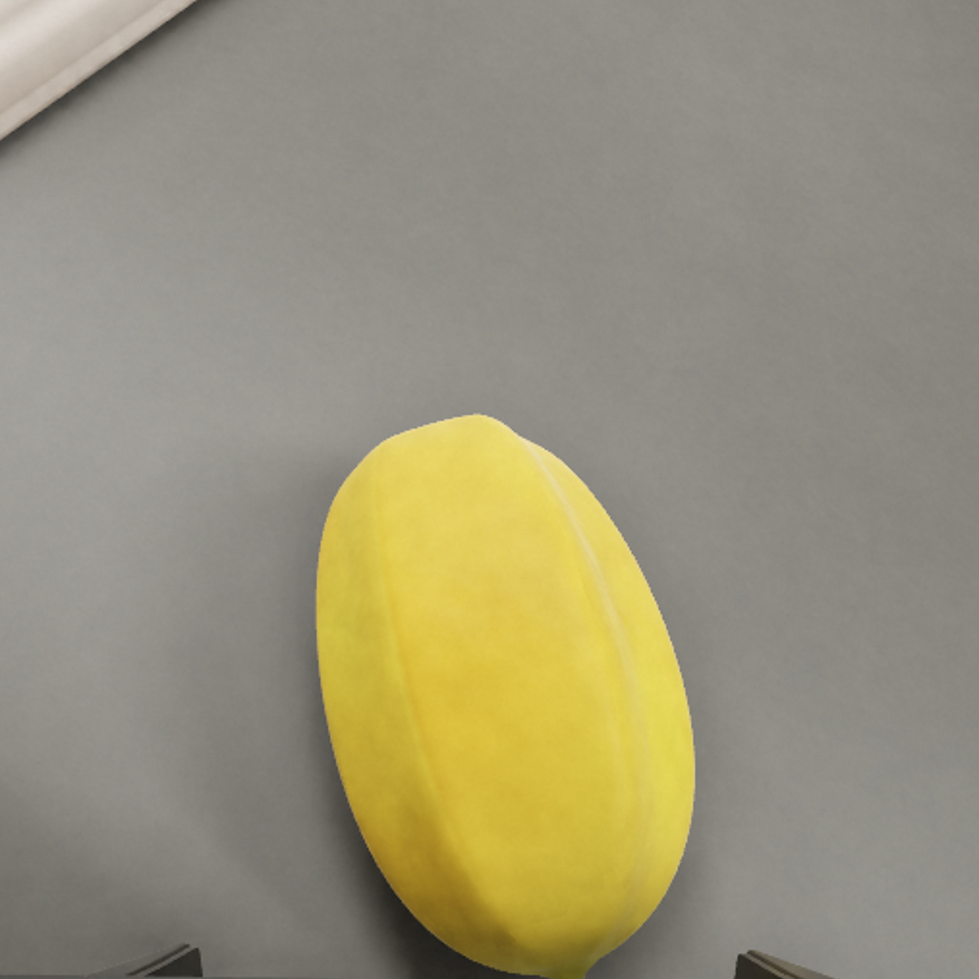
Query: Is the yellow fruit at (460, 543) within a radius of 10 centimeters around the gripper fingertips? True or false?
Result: true
